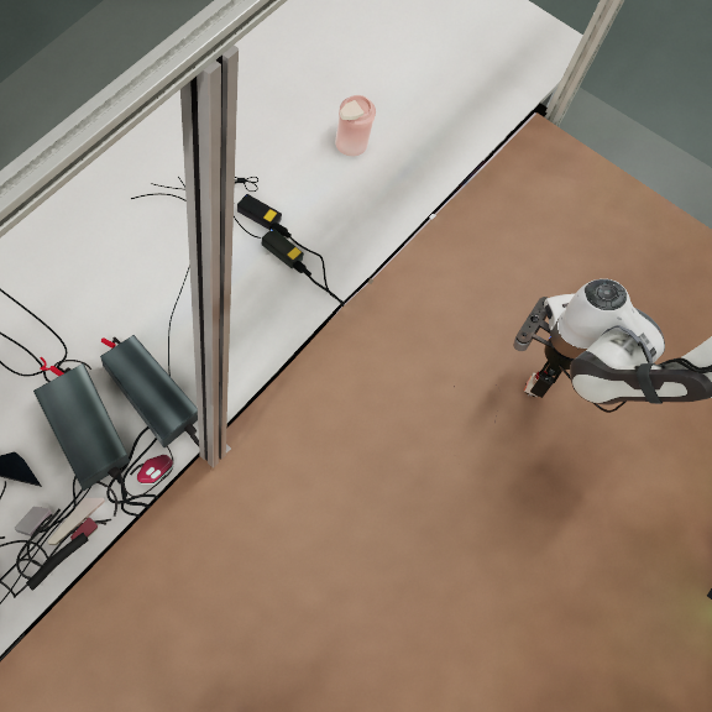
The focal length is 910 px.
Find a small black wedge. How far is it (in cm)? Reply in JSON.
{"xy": [5, 464], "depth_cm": 187.8}
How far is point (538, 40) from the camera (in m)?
2.387
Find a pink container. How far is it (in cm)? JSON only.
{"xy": [349, 130], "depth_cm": 214.8}
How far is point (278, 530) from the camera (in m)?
1.841
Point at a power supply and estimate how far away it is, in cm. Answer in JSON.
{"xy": [150, 402], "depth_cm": 189.2}
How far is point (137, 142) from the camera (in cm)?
223.4
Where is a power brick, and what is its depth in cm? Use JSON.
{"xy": [289, 254], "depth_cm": 207.4}
